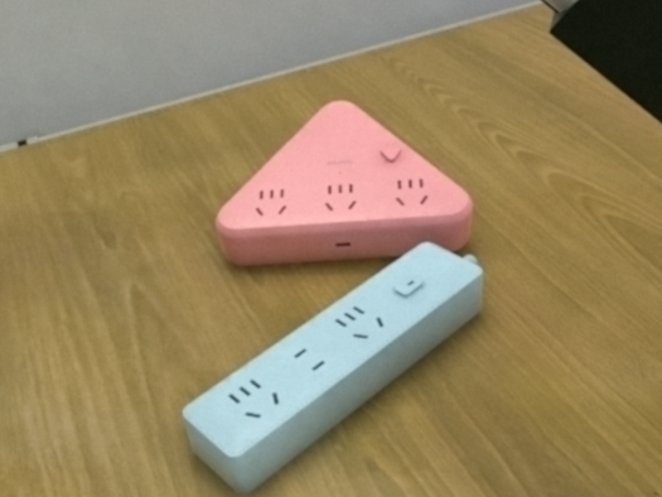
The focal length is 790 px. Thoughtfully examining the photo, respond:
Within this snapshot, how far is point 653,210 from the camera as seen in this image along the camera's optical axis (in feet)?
1.646

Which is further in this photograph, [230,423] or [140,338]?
[140,338]

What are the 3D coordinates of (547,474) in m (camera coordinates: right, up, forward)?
(0.095, -0.100, 0.350)

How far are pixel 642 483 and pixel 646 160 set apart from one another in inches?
10.55

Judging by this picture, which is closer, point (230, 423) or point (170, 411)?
point (230, 423)

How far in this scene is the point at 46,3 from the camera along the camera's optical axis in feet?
2.177

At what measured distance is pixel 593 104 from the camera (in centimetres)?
61.5

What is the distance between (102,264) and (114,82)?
27.4 centimetres

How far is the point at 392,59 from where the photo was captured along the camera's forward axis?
2.331 ft

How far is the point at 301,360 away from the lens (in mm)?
378

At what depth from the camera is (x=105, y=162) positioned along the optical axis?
612 millimetres

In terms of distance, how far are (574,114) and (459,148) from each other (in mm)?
94

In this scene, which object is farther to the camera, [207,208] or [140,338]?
[207,208]

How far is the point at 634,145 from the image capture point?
1.846 ft

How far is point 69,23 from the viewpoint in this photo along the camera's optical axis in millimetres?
679

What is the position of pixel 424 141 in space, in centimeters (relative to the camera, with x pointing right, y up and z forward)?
(6.7, 7.7, 59.3)

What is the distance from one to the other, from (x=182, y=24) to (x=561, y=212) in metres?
0.391
